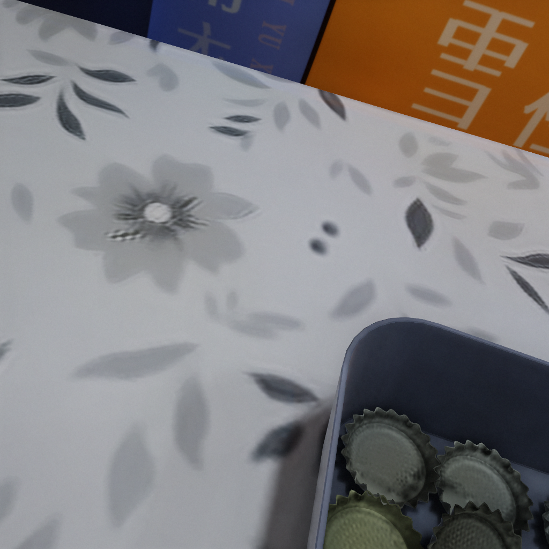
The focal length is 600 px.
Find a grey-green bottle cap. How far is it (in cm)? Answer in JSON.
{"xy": [406, 470], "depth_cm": 18.4}
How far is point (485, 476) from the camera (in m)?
0.190
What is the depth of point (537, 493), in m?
0.193
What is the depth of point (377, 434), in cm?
19.0
